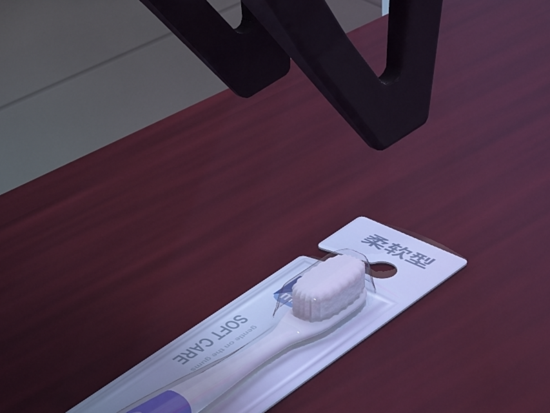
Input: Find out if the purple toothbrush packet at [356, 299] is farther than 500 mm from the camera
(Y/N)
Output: Y
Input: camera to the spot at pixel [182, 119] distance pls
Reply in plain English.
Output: From the viewpoint of this photo, the spot at pixel [182, 119] is 701 mm away.
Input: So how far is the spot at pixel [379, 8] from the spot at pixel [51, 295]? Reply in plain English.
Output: In the real scene, the spot at pixel [379, 8] and the spot at pixel [51, 295] are separated by 1841 mm, point to point.
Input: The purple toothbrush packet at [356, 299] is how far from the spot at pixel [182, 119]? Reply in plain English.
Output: The Euclidean distance from the spot at pixel [182, 119] to the purple toothbrush packet at [356, 299] measures 131 mm.
